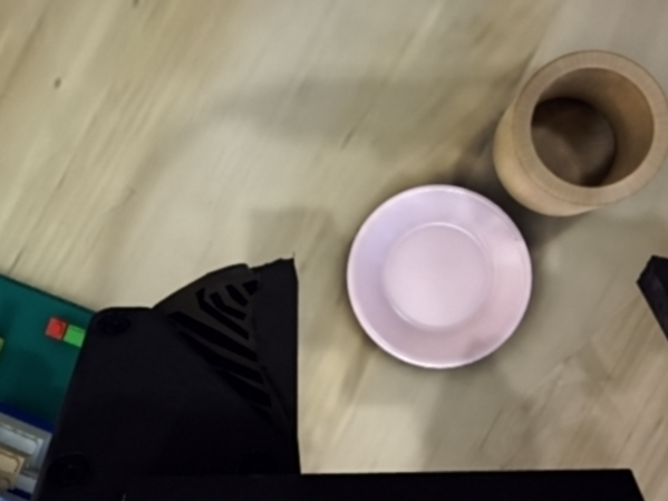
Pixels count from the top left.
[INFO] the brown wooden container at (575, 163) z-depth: 33 centimetres
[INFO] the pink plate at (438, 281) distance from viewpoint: 34 centimetres
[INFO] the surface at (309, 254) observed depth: 34 centimetres
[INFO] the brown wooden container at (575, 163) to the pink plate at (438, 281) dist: 8 centimetres
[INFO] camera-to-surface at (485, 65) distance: 34 centimetres
